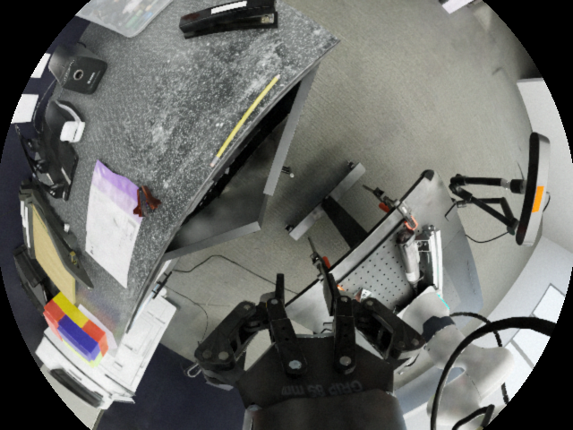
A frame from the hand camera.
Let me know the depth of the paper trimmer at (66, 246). Around 299 mm
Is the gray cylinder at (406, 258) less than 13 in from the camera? No
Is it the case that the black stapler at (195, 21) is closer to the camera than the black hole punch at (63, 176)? Yes
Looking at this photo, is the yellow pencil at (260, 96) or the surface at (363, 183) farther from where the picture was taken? The surface at (363, 183)
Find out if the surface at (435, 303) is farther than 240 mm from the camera Yes
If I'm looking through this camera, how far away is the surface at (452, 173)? Around 1184 mm
